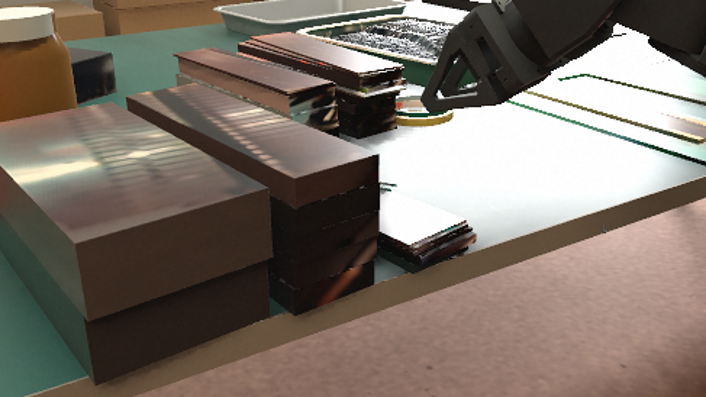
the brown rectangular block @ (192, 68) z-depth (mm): 957
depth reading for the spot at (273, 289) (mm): 528
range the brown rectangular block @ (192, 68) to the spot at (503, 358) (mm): 1126
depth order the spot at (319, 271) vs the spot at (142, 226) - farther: spot at (319, 271)
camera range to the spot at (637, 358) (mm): 1759
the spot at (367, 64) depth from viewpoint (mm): 850
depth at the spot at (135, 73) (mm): 1202
